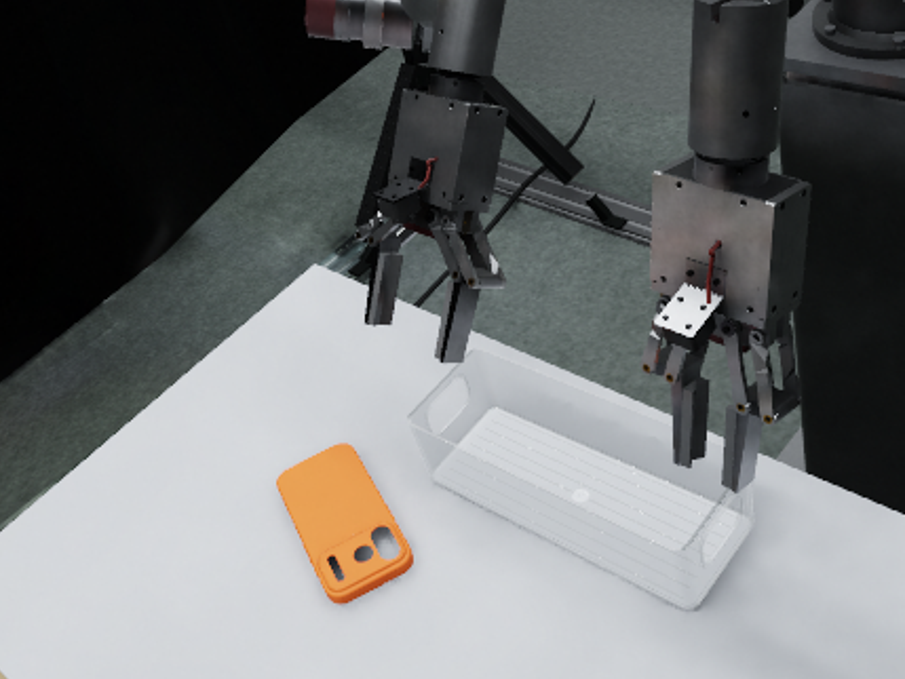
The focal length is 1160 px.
Q: I want to know how far the clear plastic tray is from the camera.
A) 59.0 centimetres
B) 96.0 centimetres
A: B
Q: need width of the orange phone case
A) 15.3 centimetres
B) 7.7 centimetres
A: B
Q: Depth estimate for the orange phone case, please.
A) 96.7 centimetres
B) 316.0 centimetres
C) 174.8 centimetres
D) 571.3 centimetres
A: A
